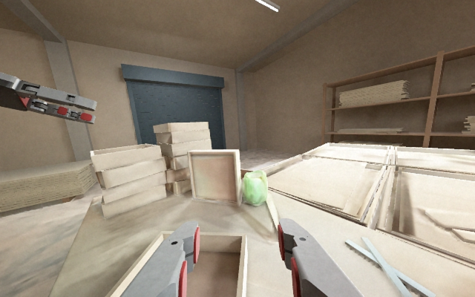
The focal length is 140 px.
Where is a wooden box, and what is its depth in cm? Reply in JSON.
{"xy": [223, 181], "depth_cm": 52.1}
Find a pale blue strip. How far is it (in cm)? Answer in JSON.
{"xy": [371, 247], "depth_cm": 29.8}
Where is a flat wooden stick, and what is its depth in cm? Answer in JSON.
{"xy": [269, 200], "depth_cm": 51.0}
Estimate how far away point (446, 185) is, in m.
0.592
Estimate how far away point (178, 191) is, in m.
0.616
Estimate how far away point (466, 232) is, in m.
0.354
